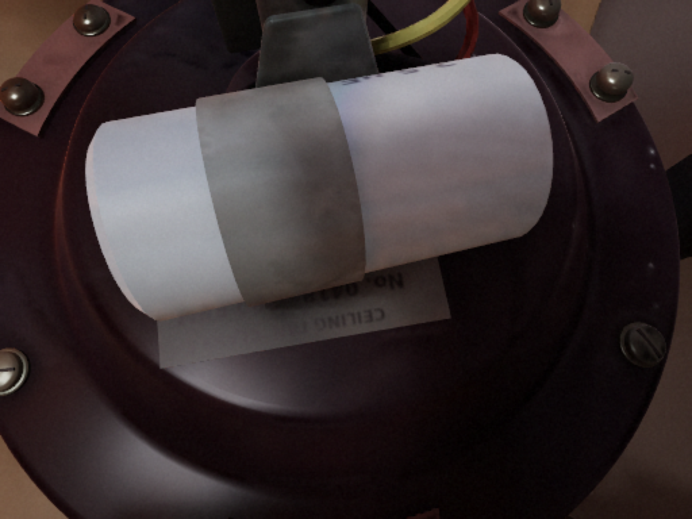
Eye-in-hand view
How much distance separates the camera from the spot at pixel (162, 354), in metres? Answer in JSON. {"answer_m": 0.084}
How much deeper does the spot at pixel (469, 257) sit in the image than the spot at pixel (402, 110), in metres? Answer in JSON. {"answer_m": 0.041}
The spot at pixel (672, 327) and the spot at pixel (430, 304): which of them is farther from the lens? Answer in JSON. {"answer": "spot at pixel (672, 327)"}
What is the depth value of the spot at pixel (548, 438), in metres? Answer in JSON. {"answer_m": 0.099}
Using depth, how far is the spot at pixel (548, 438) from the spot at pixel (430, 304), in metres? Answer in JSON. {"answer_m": 0.044}
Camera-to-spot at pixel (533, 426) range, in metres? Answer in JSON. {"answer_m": 0.099}
